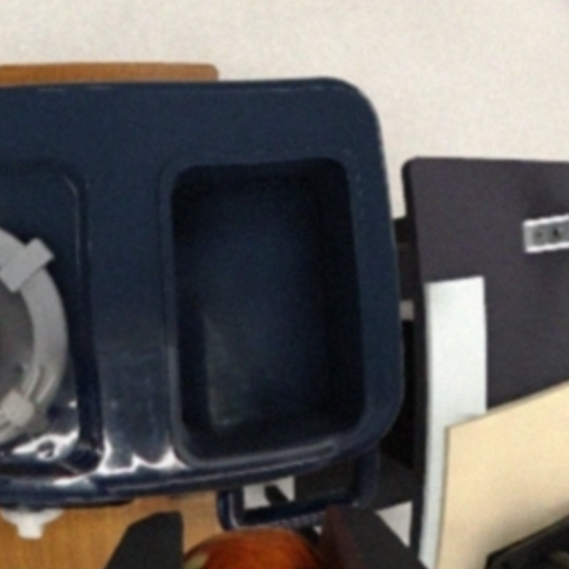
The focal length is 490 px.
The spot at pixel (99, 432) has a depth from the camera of 16 cm.
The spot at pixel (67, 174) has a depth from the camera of 16 cm.
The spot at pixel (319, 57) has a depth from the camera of 98 cm.
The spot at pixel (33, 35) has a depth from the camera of 78 cm.
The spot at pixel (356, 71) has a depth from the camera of 101 cm.
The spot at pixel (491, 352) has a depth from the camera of 28 cm.
